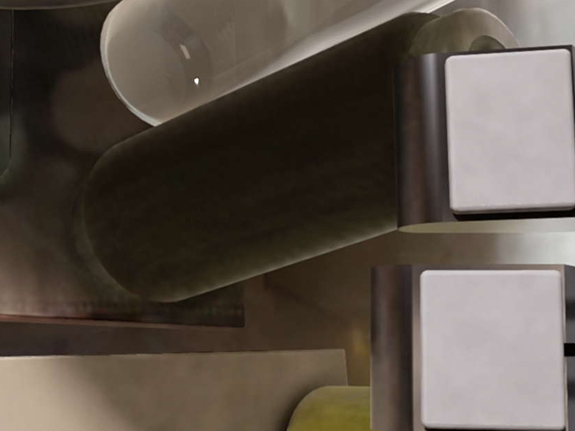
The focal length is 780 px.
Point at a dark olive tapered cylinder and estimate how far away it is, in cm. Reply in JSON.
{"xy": [133, 220], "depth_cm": 27.9}
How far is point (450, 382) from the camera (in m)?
0.128
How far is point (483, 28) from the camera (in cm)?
20.5
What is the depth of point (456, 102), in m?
0.128
